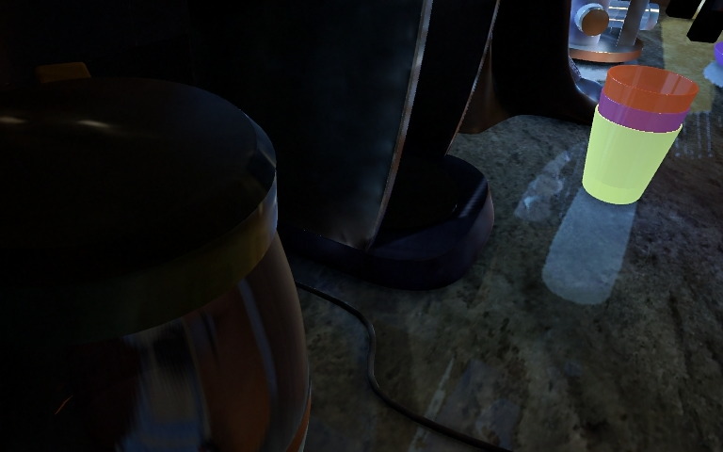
[request] I'd like the distance from the camera to the spot at 361,8. Give it in centimetres.
[reply] 31.3
[request] I'd like the distance from the camera to the spot at 202,147. Give it in centimetres.
[reply] 19.3
[request] I'd like the distance from the camera to the spice jar at 595,19. Give it in centimetres.
[reply] 86.5
[request] I'd like the distance from the camera to the lidded glass container at 89,153. Give it in centimetres.
[reply] 18.1
